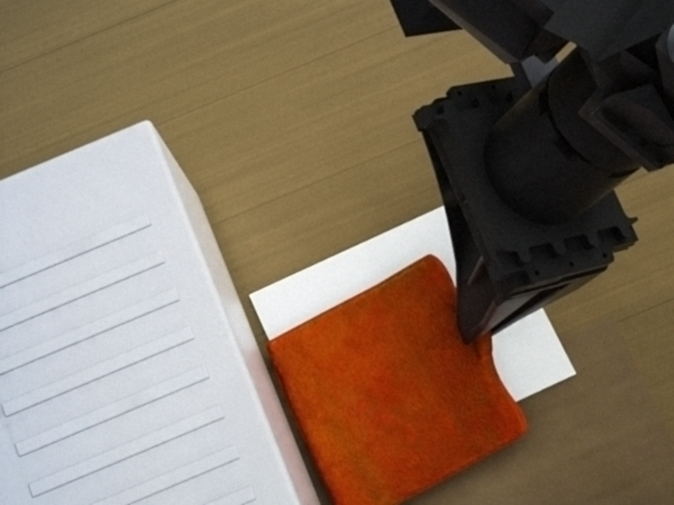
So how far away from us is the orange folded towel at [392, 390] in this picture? 27.7 inches
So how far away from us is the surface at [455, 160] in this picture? 24.2 inches
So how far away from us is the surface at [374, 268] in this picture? 29.1 inches
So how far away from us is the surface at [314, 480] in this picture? 28.1 inches
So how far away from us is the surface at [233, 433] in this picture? 23.7 inches
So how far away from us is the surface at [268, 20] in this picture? 31.0 inches
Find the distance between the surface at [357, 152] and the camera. 29.9 inches
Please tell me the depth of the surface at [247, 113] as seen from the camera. 30.4 inches
